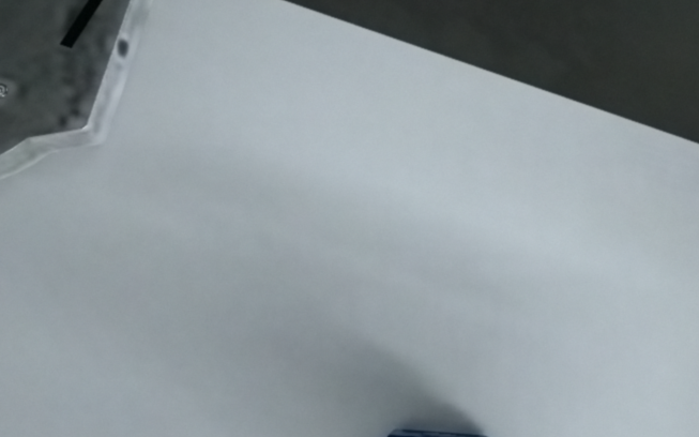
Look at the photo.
Find the real distance, not the image one, between pixel (365, 25) and the grey plate at (39, 71). Use cm. Roughly is fine.
Answer:
~97cm.
Which sits in front relative to the camera, the grey plate at (39, 71) or pixel (532, 4)?
Answer:
The grey plate at (39, 71).
What's the distance from my viewpoint to pixel (191, 249), in cm? Roughly is fine.
Answer:
~38cm.
Could you estimate how far pixel (418, 132) is from the camera, in cm? Roughly is fine.
Answer:
~38cm.
What's the z-distance of pixel (180, 152) from the camera, in cm? Roughly is fine.
Answer:
~40cm.
